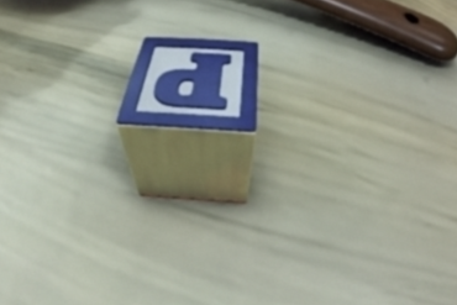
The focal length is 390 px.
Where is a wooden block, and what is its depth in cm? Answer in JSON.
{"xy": [205, 96], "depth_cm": 8.3}
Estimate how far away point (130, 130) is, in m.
0.079
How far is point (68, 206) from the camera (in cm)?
9.9
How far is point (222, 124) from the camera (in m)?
0.079
